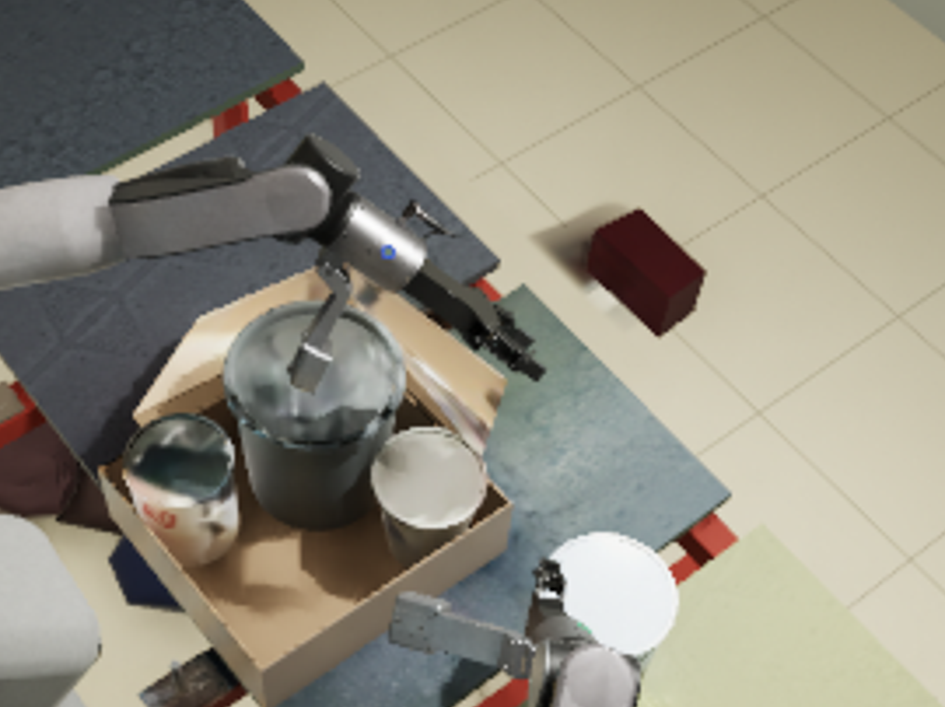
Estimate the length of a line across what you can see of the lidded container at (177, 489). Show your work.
Real size ≈ 10.6 cm
Edges: (133, 493), (233, 486)
Size in the image = √((233 - 133)² + (493 - 486)²) = 100 px
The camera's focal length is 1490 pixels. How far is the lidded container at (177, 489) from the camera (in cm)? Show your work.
Depth = focal length · real size / size in the image = 1490 · 10.6 / 100 = 157.9 cm
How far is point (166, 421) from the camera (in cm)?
162.4
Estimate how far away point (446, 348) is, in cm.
177.9
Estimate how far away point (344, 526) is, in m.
1.720
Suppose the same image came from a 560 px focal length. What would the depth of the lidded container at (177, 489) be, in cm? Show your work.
Depth = focal length · real size / size in the image = 560 · 10.6 / 100 = 59.4 cm
